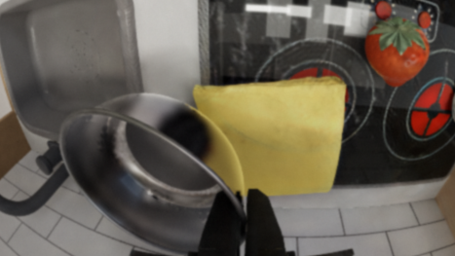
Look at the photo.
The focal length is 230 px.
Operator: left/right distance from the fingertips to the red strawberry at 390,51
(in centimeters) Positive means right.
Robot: 7.9
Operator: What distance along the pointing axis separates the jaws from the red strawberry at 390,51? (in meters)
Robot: 0.024
